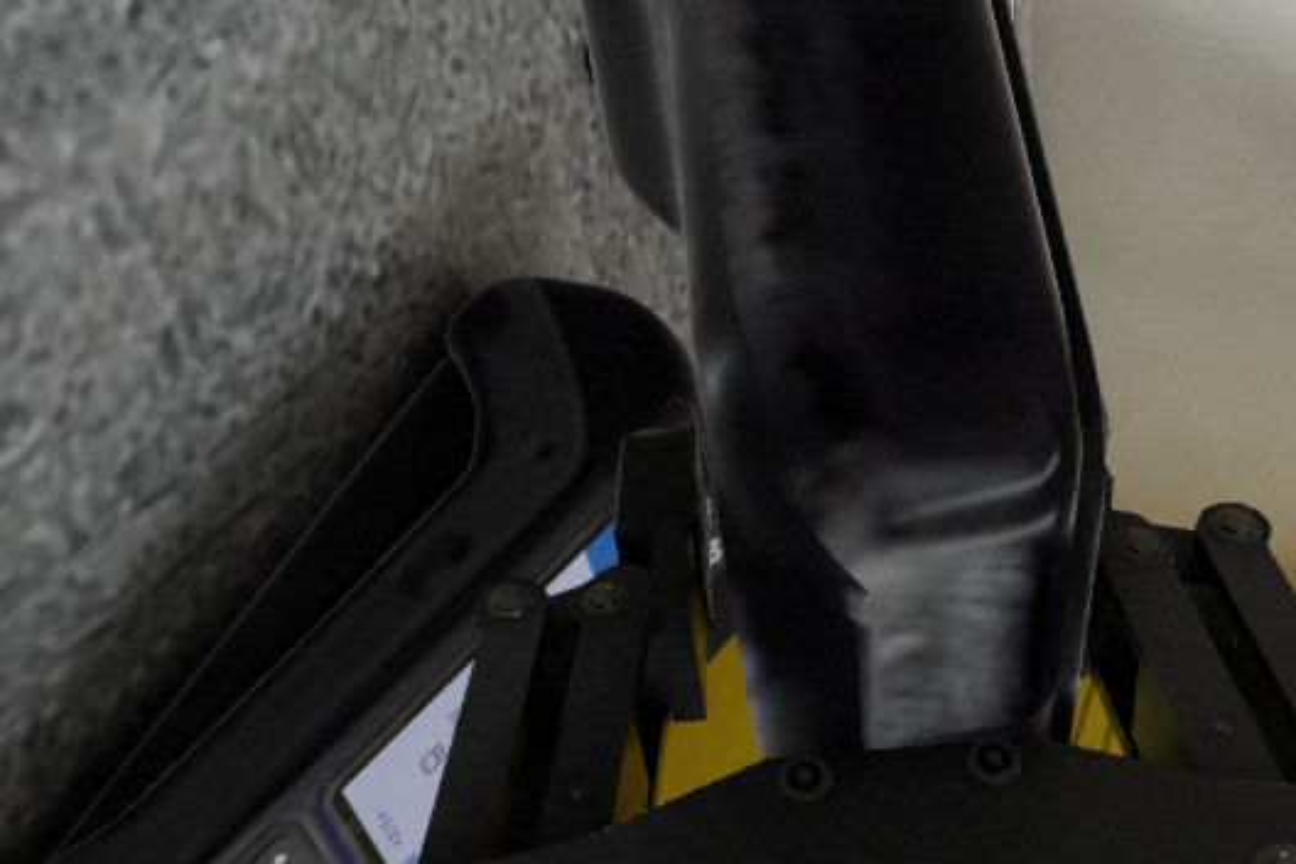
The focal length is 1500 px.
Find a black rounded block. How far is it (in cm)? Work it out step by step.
Location: (870, 305)
Edges: (690, 301), (1059, 211)
Span in the image = √((1059 − 690)² + (301 − 211)²) = 380 px
Physical span ≈ 3.3 cm
Distance from the camera = focal length × physical span ÷ span in the image = 1500 × 3.3 ÷ 380 = 13.0 cm
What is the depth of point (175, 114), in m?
0.229
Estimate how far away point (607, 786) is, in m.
0.136
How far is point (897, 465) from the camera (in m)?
0.114
